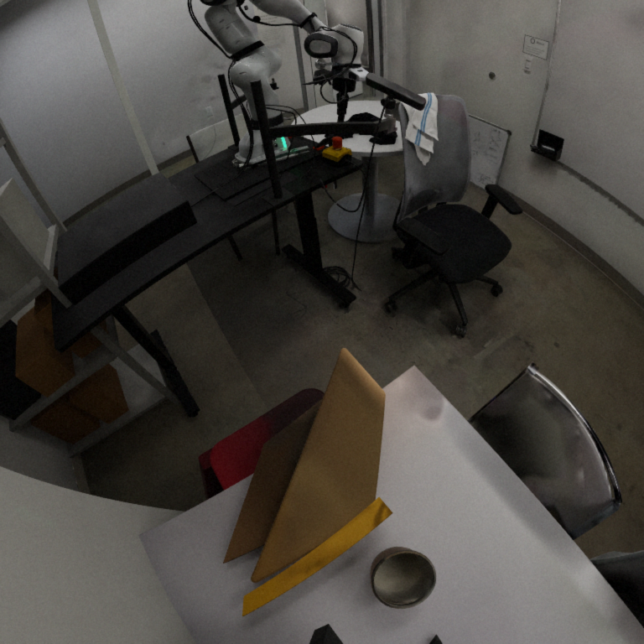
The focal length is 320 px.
Which is the closer of the two, the office chair at pixel (470,246) or the emergency stop box at pixel (329,153)? Format: JSON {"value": "emergency stop box"}
Determine whether point (548,331) is positioned at a distance of less than 1 m from the camera. Format: JSON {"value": false}
camera-to-point (249,406) minus camera-to-point (523,558)? Give it in metres. Format: JSON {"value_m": 1.02}
Distance of point (381,581) from the lens? Give it in metres. Format: JSON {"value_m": 0.43}
How far apart are the office chair at pixel (470,246) and point (34,437) in real space, point to point? Give it in metres. Format: JSON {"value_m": 2.27}
Find the depth of point (34,437). Give it in metres. Format: JSON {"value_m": 1.01}
